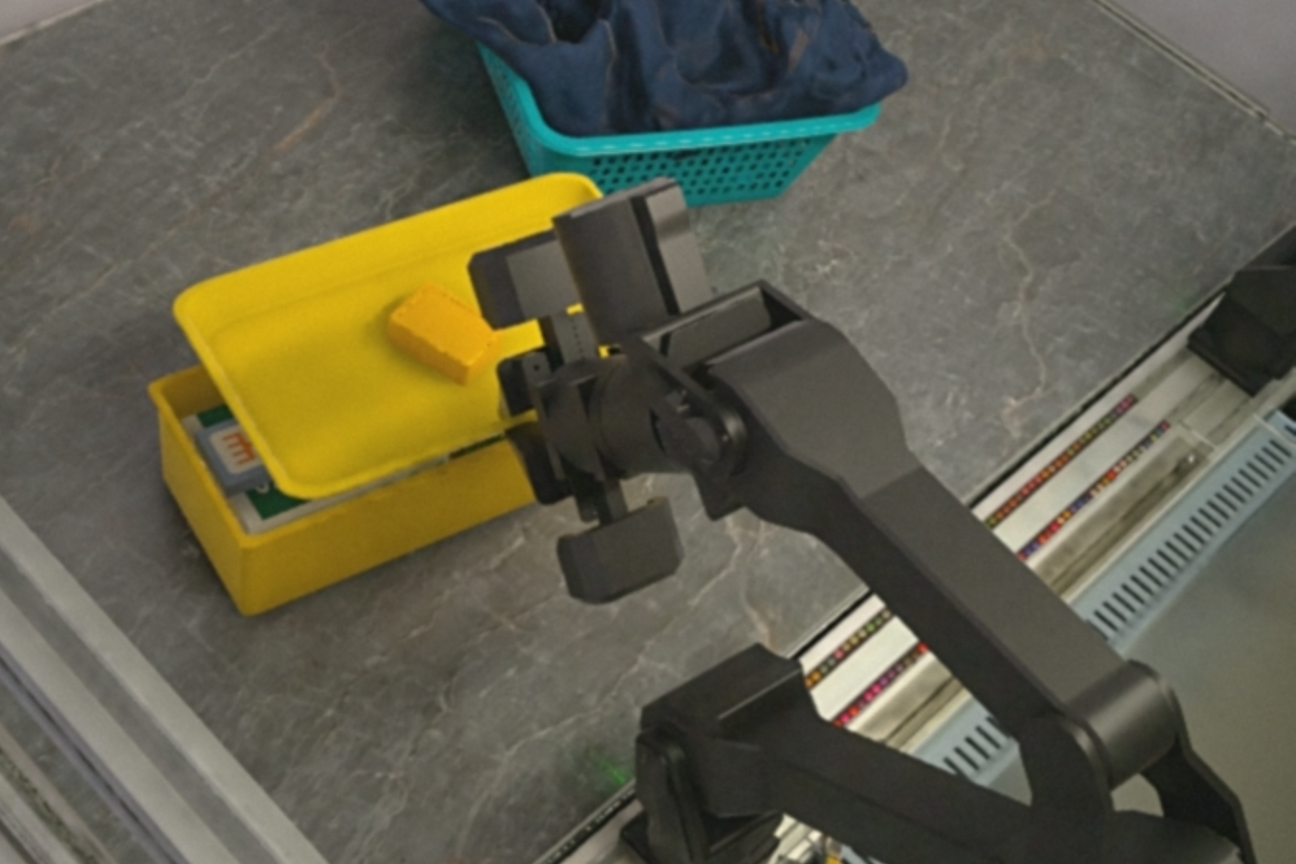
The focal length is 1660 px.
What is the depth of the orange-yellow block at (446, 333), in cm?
93.3
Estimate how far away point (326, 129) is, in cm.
119.5
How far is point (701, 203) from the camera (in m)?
1.208
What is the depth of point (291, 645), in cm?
95.3
